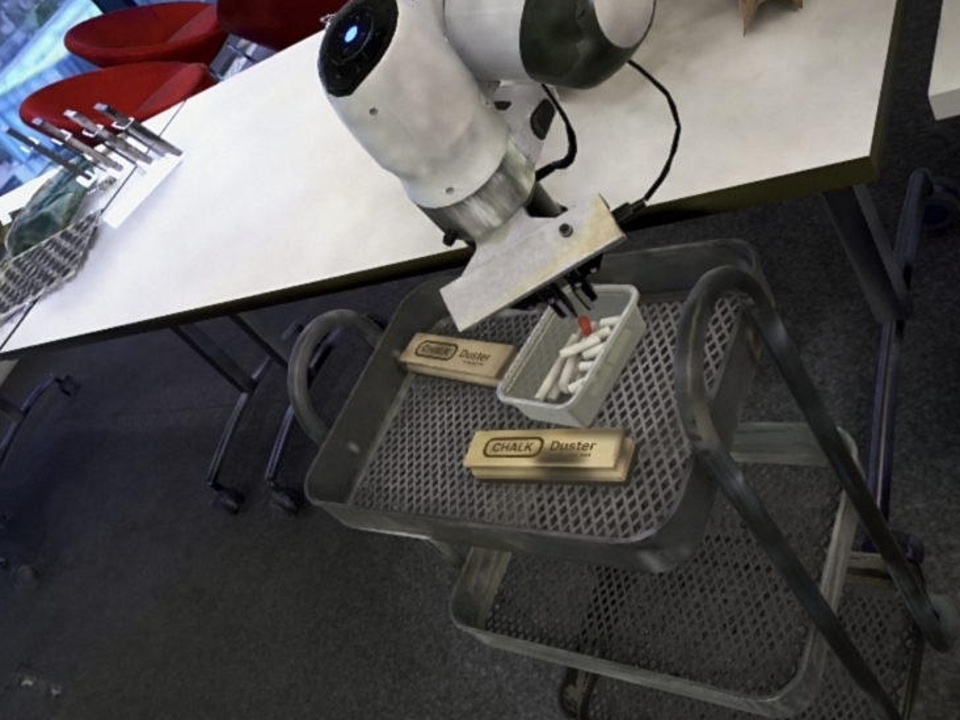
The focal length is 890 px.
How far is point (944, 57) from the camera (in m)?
0.652
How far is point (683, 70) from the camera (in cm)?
87.4
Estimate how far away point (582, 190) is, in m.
0.851
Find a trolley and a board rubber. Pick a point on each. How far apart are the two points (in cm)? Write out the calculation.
Trolley: pixel (644, 547), depth ≈ 61.9 cm
Board rubber: pixel (575, 446), depth ≈ 72.9 cm
Gap across the image ≈ 6.7 cm
Depth gap = 72.9 - 61.9 = 11.0 cm
Straight-line distance = √(gap across the image² + depth gap²) = √(6.7² + 11.0²) = 12.9 cm
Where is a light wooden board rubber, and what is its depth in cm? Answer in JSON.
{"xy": [449, 350], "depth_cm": 91.7}
